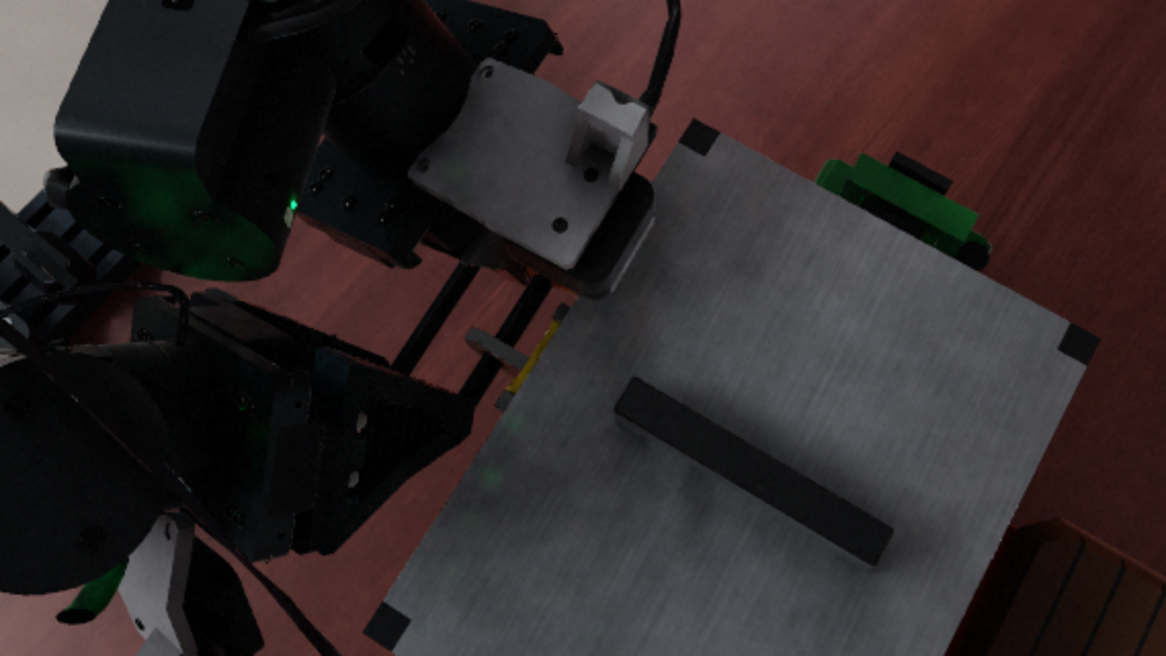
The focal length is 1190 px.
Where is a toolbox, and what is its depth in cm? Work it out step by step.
Pixel: (824, 429)
Opposite edges: (502, 395), (959, 623)
Span in the image = √((959 − 502)² + (623 − 395)²) = 511 px
Physical span ≈ 17.4 cm
Depth = focal length × physical span ÷ span in the image = 1190 × 17.4 ÷ 511 = 40.5 cm
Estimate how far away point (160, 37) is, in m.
0.300
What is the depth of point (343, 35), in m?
0.363
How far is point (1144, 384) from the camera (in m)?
0.602
